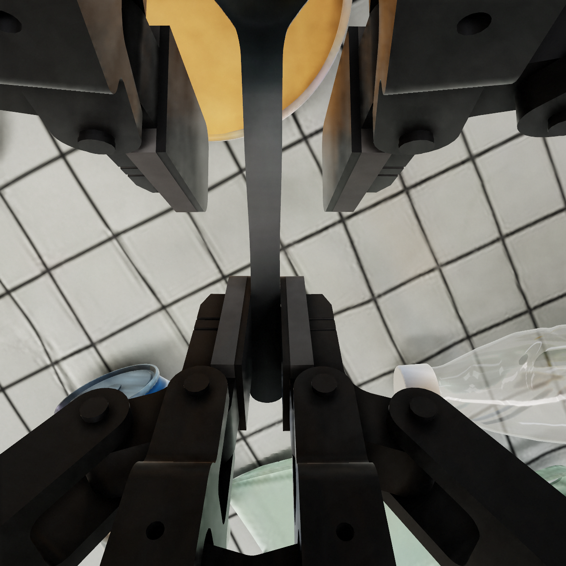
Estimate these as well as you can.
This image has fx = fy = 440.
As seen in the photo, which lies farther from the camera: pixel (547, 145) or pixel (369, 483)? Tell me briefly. Pixel (547, 145), I'd say.
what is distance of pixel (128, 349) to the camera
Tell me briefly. Pixel (128, 349) sits about 0.262 m away.
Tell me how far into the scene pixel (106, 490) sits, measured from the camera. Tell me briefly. Somewhere near 0.087 m.
